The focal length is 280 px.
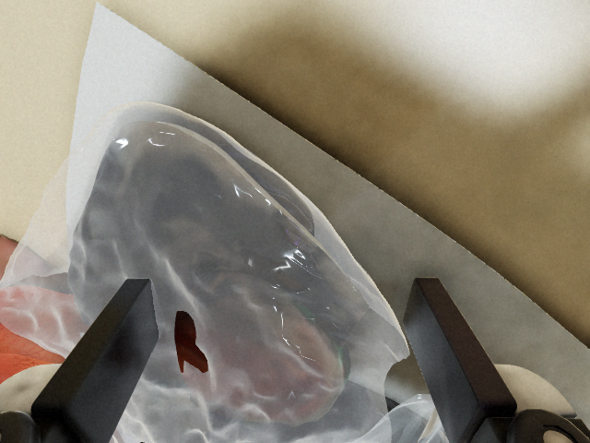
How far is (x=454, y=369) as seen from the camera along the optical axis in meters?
0.063

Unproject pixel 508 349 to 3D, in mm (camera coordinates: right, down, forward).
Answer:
(82, 49, 106)

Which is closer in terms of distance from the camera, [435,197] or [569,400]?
[435,197]

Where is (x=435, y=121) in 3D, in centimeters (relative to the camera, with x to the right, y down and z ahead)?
(4.1, -2.9, 8.1)

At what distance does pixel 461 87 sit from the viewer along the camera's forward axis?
0.250 ft

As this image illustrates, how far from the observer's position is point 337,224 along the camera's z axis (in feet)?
0.310

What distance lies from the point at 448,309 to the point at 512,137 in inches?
2.06

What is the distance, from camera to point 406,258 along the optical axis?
0.095 metres

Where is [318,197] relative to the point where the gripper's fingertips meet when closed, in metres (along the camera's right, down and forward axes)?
(0.012, -0.028, -0.009)

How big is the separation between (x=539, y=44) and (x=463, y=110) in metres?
0.021

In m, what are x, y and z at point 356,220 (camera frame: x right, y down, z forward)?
(0.020, 0.000, 0.092)

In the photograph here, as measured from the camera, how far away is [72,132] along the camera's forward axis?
11.0cm

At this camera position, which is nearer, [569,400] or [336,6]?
[336,6]

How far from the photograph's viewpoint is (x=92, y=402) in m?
0.060

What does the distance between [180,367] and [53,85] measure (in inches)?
4.40

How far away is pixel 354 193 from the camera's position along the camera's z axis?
0.087m

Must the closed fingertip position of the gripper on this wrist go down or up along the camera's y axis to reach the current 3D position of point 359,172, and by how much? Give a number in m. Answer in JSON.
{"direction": "up", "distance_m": 0.037}

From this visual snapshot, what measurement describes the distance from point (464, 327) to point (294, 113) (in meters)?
0.077

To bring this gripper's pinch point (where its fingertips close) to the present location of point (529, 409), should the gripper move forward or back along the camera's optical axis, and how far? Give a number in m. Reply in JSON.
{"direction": "back", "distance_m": 0.050}

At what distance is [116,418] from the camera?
0.068 metres

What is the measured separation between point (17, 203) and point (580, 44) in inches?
8.65

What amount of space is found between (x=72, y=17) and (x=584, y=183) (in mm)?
167

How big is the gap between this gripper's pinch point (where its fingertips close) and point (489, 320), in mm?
77

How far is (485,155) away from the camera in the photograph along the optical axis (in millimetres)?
83
